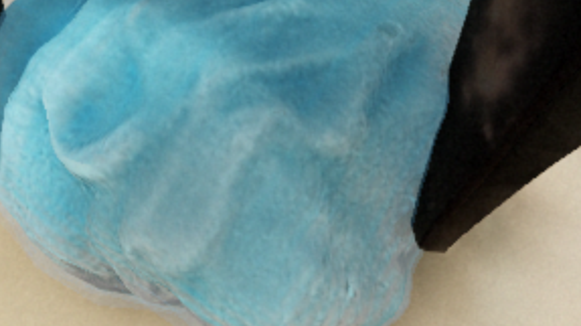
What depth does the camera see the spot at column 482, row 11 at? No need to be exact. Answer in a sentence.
That's 8 centimeters.
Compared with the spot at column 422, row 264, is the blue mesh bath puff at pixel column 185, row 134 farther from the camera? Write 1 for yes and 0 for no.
0
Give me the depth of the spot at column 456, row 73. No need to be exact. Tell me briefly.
Maybe 9 centimeters.
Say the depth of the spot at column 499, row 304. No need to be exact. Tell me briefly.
15 centimeters, roughly.
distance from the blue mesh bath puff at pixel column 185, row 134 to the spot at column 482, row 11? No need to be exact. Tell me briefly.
roughly 6 centimeters
